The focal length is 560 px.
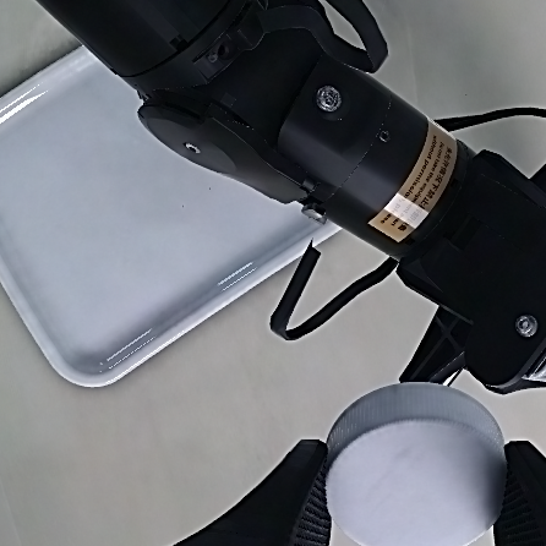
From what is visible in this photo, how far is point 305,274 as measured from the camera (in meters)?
0.221

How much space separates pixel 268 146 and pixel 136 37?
0.057 metres

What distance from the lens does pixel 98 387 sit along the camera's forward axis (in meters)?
0.347

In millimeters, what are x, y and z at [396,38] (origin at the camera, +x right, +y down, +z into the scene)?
(84, -172, 377)

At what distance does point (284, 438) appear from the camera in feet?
1.184

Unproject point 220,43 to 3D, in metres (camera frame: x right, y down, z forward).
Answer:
(-0.018, -0.069, 0.161)

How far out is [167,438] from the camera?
35.2cm

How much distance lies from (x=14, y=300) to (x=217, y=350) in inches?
5.31

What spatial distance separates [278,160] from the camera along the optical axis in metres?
0.187

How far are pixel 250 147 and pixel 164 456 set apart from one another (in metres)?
0.244

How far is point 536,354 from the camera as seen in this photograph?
0.153m

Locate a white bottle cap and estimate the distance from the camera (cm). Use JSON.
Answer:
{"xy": [432, 465], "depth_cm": 10.2}

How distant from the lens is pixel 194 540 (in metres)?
0.075

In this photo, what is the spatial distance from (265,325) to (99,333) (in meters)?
0.107

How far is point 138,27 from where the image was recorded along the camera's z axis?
0.487ft
